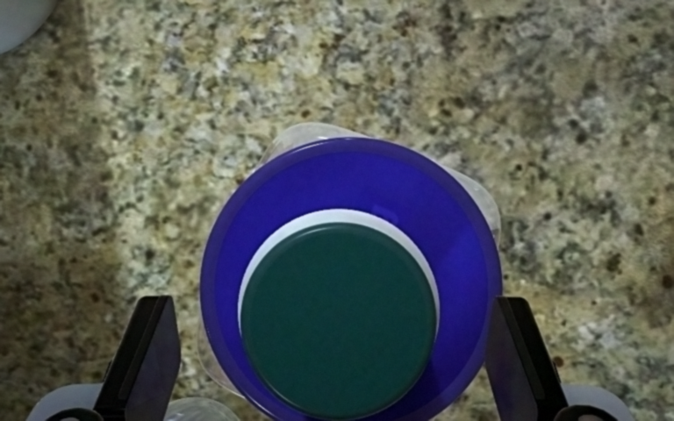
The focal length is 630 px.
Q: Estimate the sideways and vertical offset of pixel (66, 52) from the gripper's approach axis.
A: Left 0.179 m, down 0.020 m
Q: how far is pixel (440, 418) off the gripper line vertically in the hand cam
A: Down 0.216 m
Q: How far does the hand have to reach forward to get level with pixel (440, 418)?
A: 0.150 m
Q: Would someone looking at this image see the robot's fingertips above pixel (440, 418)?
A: Yes
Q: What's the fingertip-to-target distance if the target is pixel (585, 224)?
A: 0.297 m
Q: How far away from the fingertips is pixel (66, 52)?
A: 0.339 m
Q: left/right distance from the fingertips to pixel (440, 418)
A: Right 0.067 m
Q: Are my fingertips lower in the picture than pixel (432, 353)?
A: No
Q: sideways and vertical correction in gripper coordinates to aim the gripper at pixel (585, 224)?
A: Right 0.163 m, down 0.114 m
